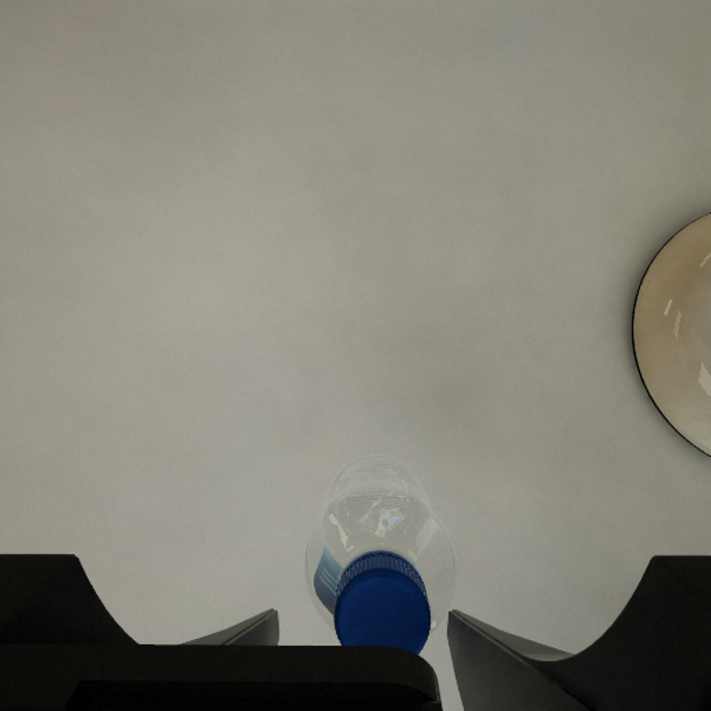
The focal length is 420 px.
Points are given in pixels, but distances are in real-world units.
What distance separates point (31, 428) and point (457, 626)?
0.31 metres

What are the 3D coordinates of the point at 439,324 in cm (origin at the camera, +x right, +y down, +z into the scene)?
(5.8, -2.2, 28.7)

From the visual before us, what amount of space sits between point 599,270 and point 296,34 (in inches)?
10.95

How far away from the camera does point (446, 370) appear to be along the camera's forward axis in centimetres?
28.4

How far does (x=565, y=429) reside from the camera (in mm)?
278

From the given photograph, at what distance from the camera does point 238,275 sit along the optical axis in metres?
0.29

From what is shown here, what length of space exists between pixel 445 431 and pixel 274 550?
5.49 inches

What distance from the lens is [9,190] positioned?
306 millimetres

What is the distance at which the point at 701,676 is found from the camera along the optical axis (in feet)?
0.13

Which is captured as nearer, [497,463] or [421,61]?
[497,463]

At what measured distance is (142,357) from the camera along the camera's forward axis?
11.50 inches

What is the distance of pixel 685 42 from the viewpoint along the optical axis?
29.8 centimetres

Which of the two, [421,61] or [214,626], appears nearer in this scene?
[214,626]

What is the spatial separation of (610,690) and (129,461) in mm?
300

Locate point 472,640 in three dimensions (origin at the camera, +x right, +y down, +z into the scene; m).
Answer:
(0.031, 0.076, 0.111)

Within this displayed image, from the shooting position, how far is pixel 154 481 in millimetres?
285
